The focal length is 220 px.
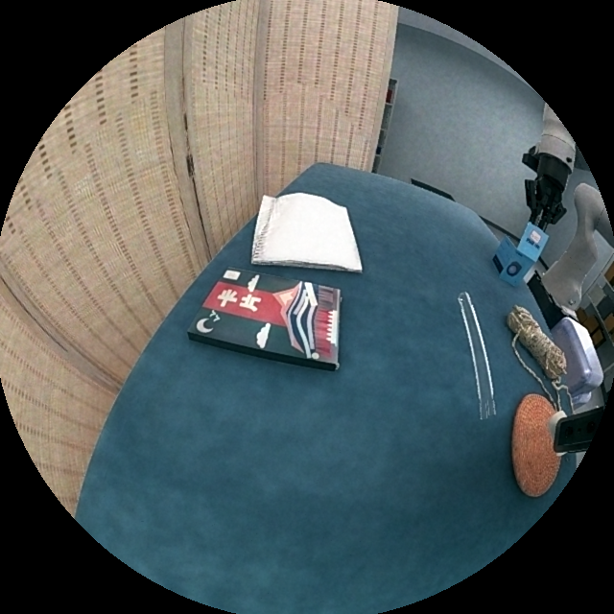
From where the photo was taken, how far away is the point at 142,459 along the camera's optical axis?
0.396ft

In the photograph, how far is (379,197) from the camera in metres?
0.529

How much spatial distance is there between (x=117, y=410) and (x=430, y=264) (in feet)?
1.612

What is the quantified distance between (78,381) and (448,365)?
790mm

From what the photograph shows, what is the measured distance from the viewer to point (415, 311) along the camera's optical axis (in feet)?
0.863

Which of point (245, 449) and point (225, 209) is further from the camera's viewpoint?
point (225, 209)

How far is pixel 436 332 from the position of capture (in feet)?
0.798

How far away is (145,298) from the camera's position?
1.417 feet

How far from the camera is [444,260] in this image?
1.172ft

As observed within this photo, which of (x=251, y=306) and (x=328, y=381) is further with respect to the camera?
(x=251, y=306)

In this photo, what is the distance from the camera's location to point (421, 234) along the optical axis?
412 mm

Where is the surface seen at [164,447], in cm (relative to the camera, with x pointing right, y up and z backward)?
(-12.6, -12.4, -13.4)

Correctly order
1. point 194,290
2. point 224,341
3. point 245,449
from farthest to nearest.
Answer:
point 194,290 → point 224,341 → point 245,449

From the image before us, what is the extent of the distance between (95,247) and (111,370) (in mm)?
400

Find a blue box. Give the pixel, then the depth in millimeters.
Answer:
(512, 271), 328 millimeters

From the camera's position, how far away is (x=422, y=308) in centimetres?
26.8

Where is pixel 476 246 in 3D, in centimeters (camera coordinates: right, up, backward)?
(44.8, 16.1, -43.7)

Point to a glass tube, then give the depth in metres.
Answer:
[468, 311], 0.250 metres

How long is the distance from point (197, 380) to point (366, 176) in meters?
0.804

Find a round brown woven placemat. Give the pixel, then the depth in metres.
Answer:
(529, 409), 0.160 metres
